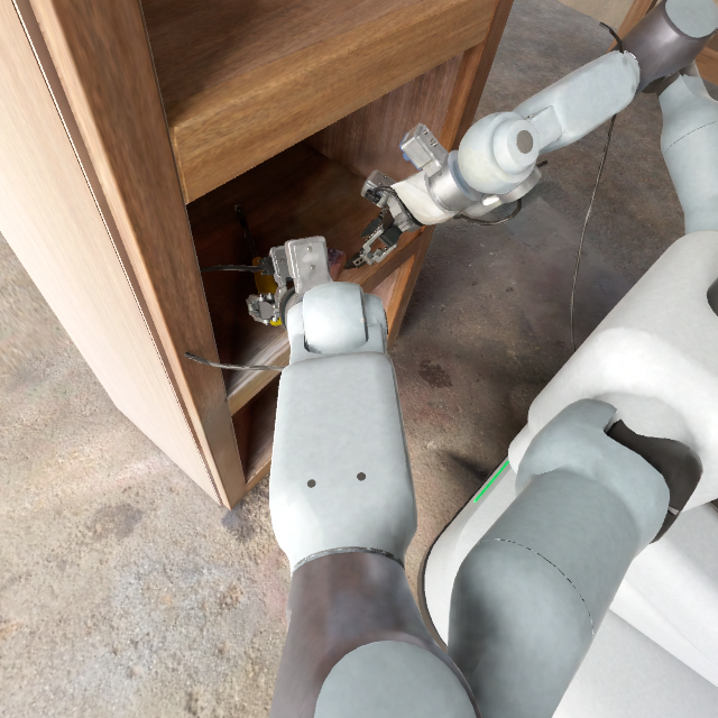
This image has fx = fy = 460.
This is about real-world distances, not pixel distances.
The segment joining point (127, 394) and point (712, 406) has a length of 90.9 cm.
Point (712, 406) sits 41.4 cm from the camera.
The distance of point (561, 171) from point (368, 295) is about 194.4 cm.
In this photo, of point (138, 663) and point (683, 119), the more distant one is point (138, 663).
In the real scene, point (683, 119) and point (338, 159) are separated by 65.3 cm, point to point.
